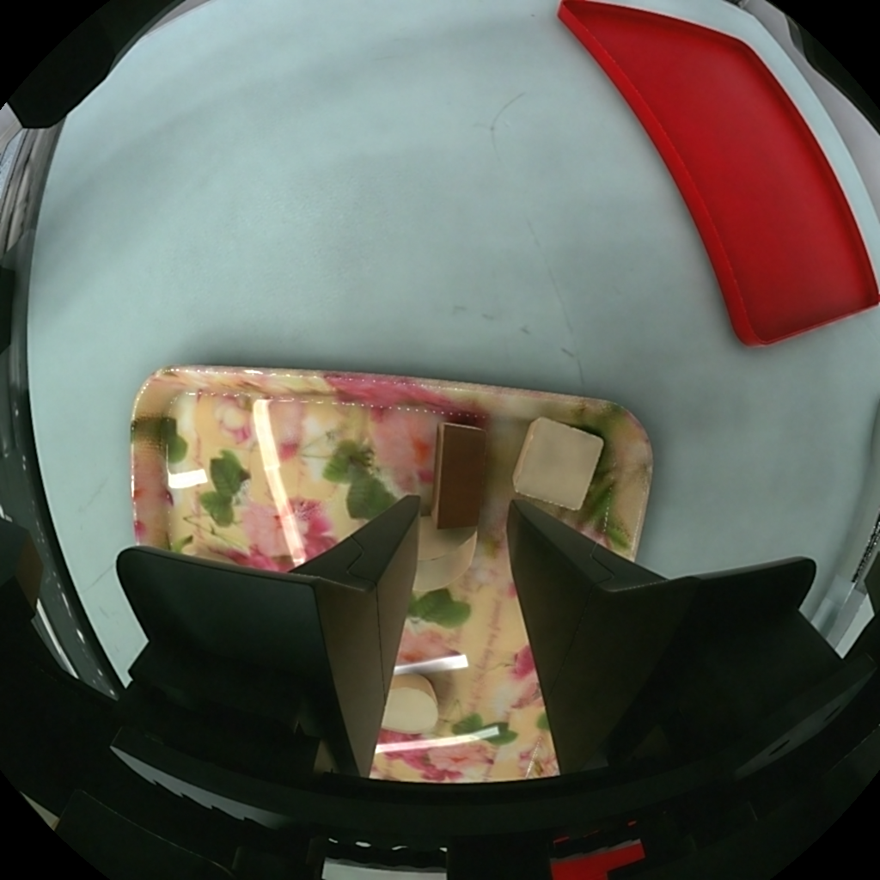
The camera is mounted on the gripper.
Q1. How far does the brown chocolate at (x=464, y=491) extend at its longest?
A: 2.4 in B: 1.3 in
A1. B

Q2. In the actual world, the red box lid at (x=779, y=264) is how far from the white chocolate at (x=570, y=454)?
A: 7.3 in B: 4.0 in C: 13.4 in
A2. A

